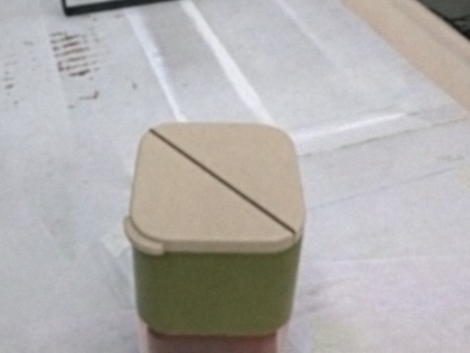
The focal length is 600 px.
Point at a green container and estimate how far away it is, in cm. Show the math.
Location: (180, 222)
Edge pixels: (133, 274), (297, 274)
Span in the image = 297 - 133 = 164 px
Actual span ≈ 5.6 cm
Distance = focal length · actual span / span in the image = 600 · 5.6 / 164 = 20.5 cm
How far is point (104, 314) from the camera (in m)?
0.308
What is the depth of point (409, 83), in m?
0.477
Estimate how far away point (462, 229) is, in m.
0.358
